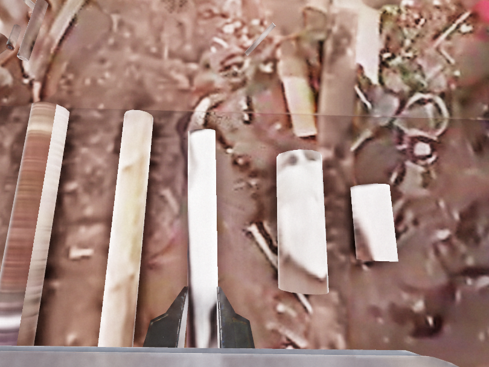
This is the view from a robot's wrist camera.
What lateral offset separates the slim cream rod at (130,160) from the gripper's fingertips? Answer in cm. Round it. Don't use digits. left by four centimetres
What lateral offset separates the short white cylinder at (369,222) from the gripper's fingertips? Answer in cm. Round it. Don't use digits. right by nine centimetres
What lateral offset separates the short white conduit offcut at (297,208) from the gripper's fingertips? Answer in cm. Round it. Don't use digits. right by five centimetres
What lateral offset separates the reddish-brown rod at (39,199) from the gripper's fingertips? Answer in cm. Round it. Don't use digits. left by ten centimetres
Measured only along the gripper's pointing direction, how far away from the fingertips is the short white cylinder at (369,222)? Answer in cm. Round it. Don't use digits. two centimetres
